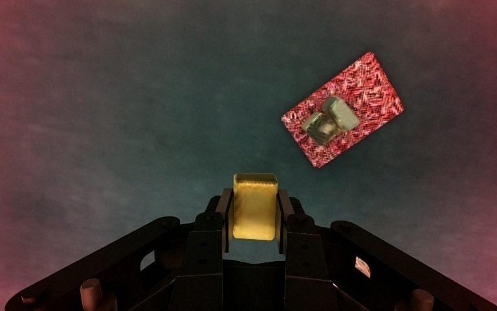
<question>The gripper must shift which way to line up with the joined rounded blocks seen at column 335, row 120, left or right?</question>
<answer>right</answer>
<question>My hand camera: how far up or down to the joined rounded blocks seen at column 335, row 120 from my aim, in inches?</question>
<answer>1.9 in up</answer>
<question>How far ahead of your fingertips is the joined rounded blocks seen at column 335, row 120, counting only the way the gripper faces, in inches?</question>
<answer>1.8 in</answer>
